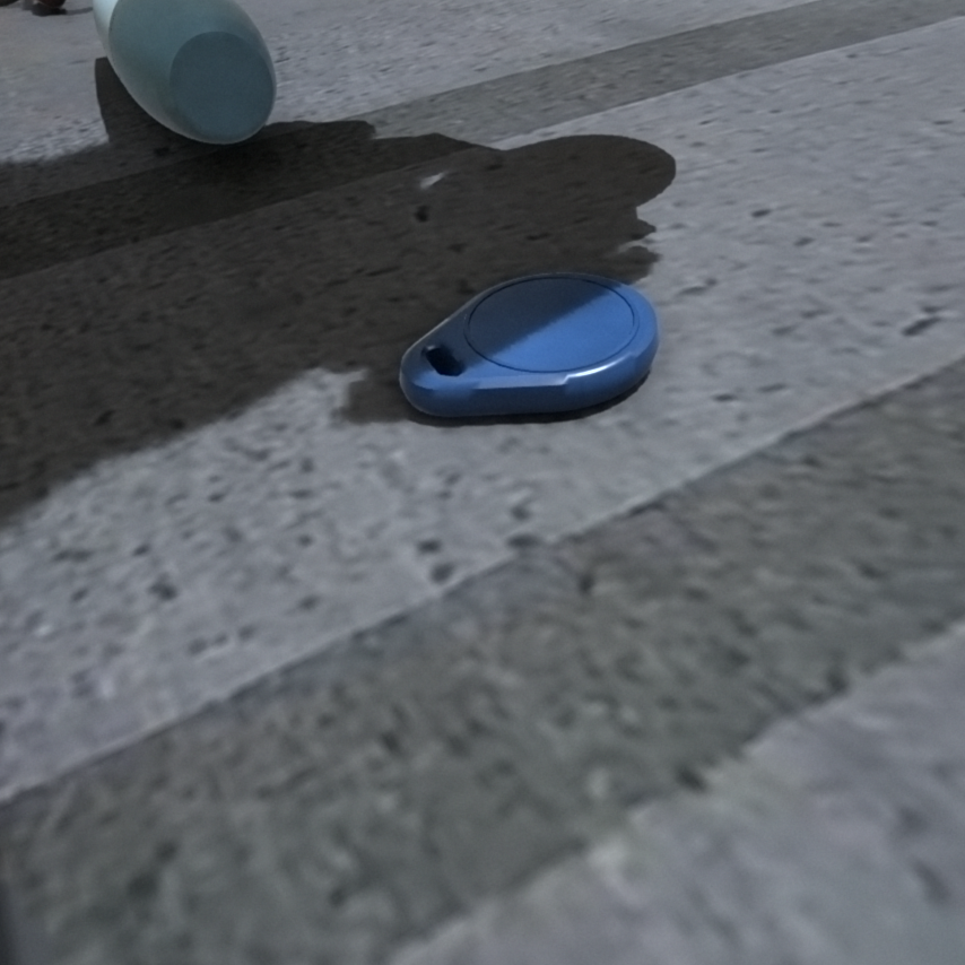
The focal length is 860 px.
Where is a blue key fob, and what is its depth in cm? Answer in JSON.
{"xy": [615, 339], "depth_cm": 10.3}
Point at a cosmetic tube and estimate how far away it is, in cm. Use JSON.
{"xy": [191, 88], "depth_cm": 14.1}
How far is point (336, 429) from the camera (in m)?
0.10
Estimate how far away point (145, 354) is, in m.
0.12
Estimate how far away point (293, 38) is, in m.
0.21
